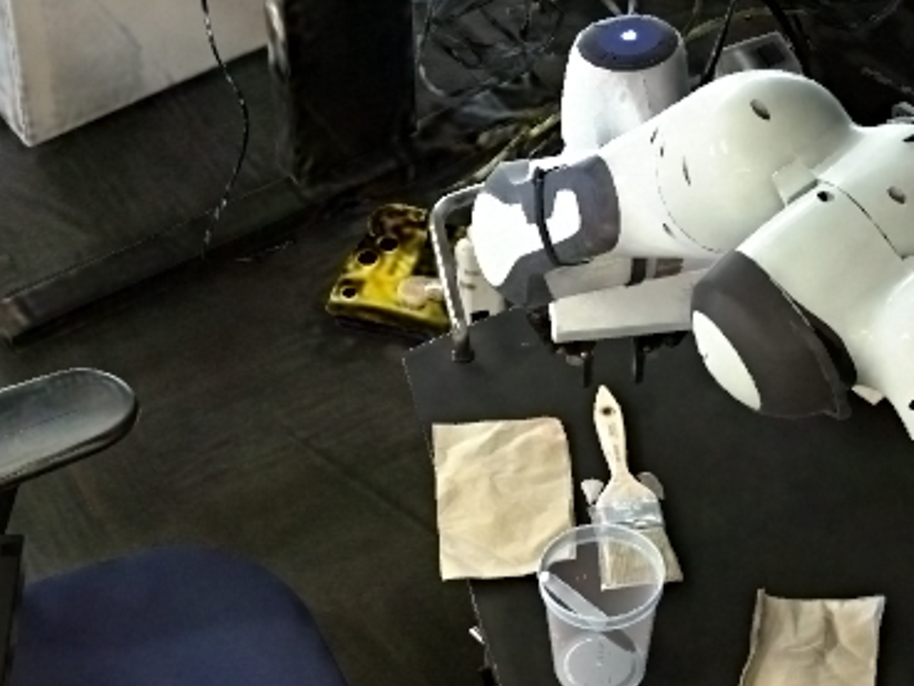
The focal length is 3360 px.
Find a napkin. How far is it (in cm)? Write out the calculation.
Position in the image: (505, 528)
Endpoints: (437, 503), (570, 494)
Size in pixels = sqrt((570 - 437)^2 + (503 - 494)^2) = 133 px
True size: about 10.5 cm
Distance = focal length * true size / size in pixels = 3360 * 10.5 / 133 = 265.3 cm
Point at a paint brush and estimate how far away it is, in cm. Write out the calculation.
Position in the image: (622, 508)
Endpoints: (589, 510), (653, 476)
Size in pixels = sqrt((653 - 589)^2 + (510 - 476)^2) = 72 px
True size: about 6.0 cm
Distance = focal length * true size / size in pixels = 3360 * 6.0 / 72 = 280.0 cm
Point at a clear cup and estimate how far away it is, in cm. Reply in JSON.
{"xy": [584, 553], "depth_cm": 249.8}
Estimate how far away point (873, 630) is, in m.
2.520
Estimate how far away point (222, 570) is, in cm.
296.8
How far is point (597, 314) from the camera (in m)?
2.396
